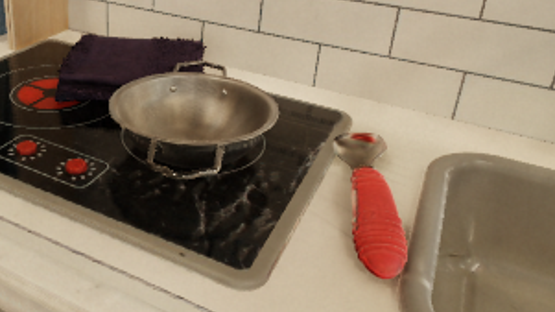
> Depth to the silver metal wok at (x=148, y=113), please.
around 0.348 m
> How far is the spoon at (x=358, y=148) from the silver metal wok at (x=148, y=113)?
around 0.134 m
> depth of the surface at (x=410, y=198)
around 0.333 m
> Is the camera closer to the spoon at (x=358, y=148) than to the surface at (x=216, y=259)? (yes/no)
no
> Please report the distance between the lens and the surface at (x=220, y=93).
around 0.365 m
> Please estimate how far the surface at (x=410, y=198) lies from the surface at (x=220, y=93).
around 0.129 m
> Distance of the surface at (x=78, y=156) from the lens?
around 0.311 m
